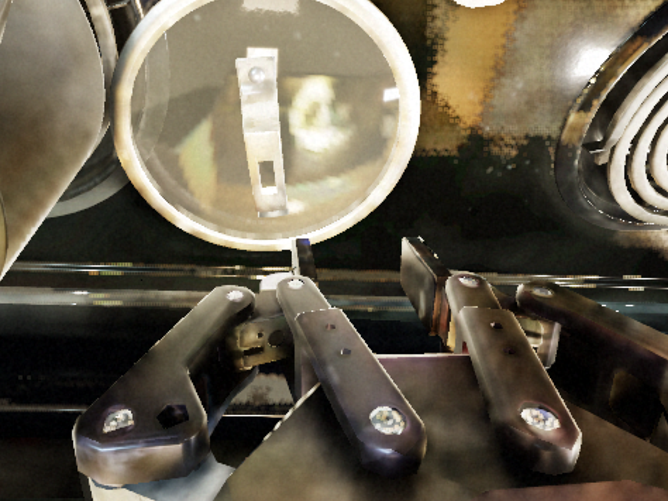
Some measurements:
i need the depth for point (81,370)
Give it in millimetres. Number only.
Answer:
267
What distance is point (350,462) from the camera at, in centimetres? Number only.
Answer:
7.3
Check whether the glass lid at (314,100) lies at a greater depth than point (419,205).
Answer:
no
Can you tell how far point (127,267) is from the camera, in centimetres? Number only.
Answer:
29.2
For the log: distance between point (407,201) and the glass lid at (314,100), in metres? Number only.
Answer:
0.108
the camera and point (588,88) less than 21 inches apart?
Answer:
yes
